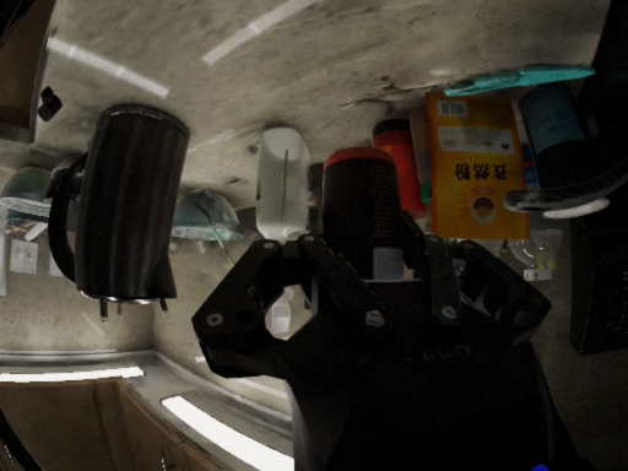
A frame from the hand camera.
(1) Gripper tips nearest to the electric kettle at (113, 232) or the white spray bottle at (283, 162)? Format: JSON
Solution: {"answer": "white spray bottle"}
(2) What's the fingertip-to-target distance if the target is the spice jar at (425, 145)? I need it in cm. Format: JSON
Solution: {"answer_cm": 16.3}
